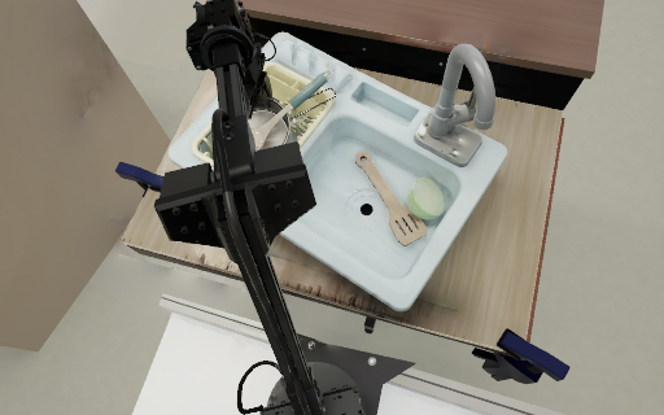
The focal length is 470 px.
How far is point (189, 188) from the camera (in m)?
0.324
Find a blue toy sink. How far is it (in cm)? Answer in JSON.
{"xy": [376, 267], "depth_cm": 63.5}
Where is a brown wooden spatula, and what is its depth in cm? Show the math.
Pixel: (368, 165)
Opposite edges: (361, 150), (416, 241)
Apparent span = sqrt((416 - 361)^2 + (241 - 150)^2) = 106 px
True span: about 15.8 cm
Depth = focal length * true span / apparent span = 470 * 15.8 / 106 = 70.1 cm
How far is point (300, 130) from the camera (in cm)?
72.5
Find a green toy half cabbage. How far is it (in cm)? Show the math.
Pixel: (424, 201)
Opposite edges: (416, 181), (434, 218)
Apparent span = sqrt((434 - 416)^2 + (218 - 181)^2) = 41 px
True span: about 5.5 cm
Depth = focal length * true span / apparent span = 470 * 5.5 / 41 = 63.0 cm
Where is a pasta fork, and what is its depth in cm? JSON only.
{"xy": [265, 130], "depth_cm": 65.4}
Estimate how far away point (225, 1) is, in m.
0.492
